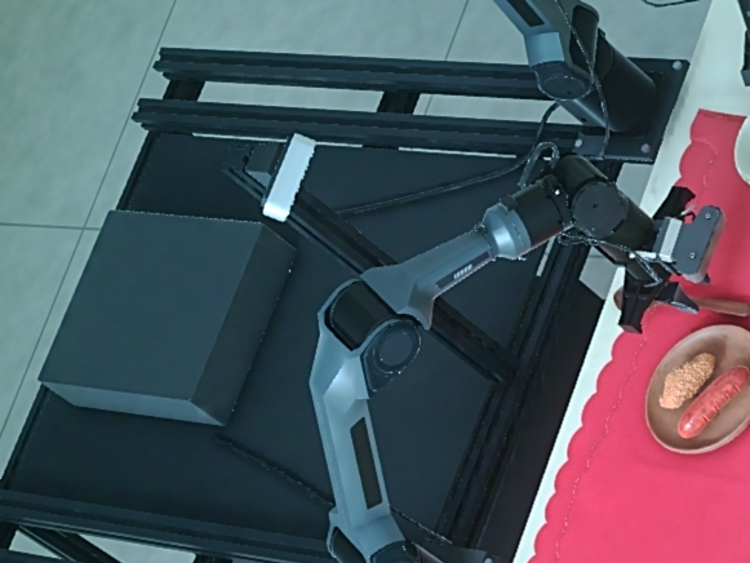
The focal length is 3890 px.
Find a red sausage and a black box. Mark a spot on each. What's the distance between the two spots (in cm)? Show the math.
Red sausage: at (687, 424), depth ~ 402.6 cm
Black box: at (165, 344), depth ~ 450.1 cm
Offset in the image plane ~ 58.7 cm
Depth offset = 450.1 - 402.6 = 47.5 cm
Straight-line distance = sqrt(offset in the image plane**2 + depth offset**2) = sqrt(58.7**2 + 47.5**2) = 75.5 cm
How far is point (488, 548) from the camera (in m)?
4.484
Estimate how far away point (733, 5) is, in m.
4.312
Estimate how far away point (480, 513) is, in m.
4.233
